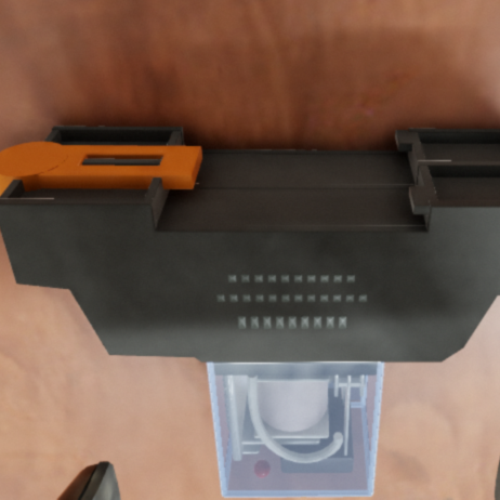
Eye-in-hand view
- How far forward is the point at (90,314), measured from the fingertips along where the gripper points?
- 10 millimeters.
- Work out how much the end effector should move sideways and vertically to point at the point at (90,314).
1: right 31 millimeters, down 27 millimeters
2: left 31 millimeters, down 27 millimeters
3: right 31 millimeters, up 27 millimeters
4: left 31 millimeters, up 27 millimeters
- 4: left 31 millimeters, up 27 millimeters
